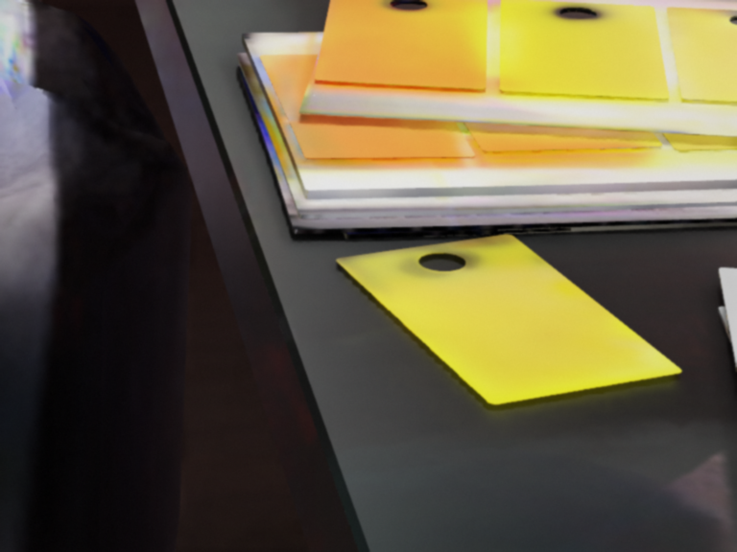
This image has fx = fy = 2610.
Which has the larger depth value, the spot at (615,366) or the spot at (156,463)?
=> spot at (156,463)
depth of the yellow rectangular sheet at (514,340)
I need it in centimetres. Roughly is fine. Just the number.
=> 55
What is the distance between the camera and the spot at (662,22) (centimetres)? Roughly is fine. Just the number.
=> 73
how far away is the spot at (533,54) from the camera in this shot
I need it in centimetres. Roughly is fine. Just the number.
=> 70
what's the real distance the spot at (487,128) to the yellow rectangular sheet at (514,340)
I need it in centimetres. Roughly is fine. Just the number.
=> 11
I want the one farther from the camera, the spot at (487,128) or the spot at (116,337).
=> spot at (116,337)
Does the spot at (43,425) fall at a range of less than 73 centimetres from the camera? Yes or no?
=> No.
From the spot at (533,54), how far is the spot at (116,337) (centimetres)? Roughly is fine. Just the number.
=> 39
